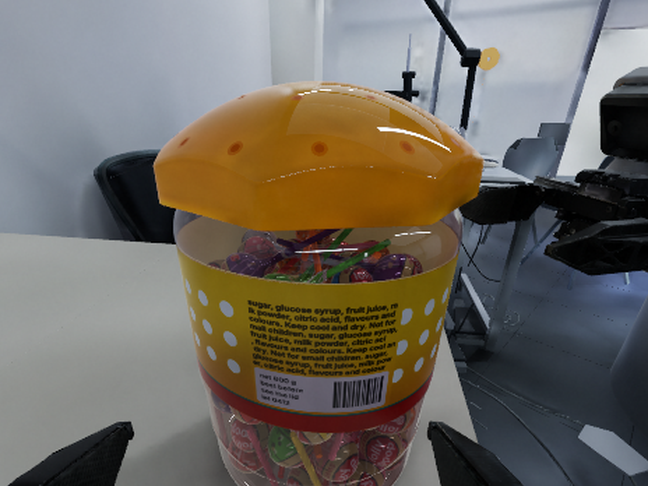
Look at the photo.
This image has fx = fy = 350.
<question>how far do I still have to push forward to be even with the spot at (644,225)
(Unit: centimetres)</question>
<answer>10.9 cm</answer>
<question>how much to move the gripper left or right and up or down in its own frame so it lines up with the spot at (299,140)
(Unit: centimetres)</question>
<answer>right 0.5 cm / up 7.3 cm</answer>
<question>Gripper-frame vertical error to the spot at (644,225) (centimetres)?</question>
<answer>up 2.9 cm</answer>
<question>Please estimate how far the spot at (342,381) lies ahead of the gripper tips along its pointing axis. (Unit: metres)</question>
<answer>0.046 m</answer>
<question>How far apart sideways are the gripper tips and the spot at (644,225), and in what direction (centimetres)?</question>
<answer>right 18.4 cm</answer>
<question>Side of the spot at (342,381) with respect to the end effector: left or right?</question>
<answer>right</answer>
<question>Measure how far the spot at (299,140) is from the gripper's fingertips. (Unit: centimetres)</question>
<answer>8.9 cm</answer>
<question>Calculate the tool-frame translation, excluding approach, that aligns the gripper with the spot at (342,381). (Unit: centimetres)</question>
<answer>right 2.2 cm / down 2.1 cm</answer>
